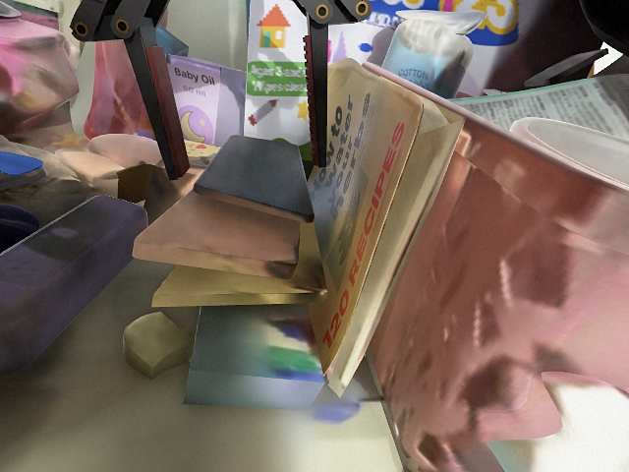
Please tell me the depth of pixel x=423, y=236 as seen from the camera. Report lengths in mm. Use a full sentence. The picture puts pixel x=423, y=236 at a depth of 162 mm.
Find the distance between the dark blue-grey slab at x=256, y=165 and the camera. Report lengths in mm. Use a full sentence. As far as I can tell, the dark blue-grey slab at x=256, y=165 is 245 mm from the camera.
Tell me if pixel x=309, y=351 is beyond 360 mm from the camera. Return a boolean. false
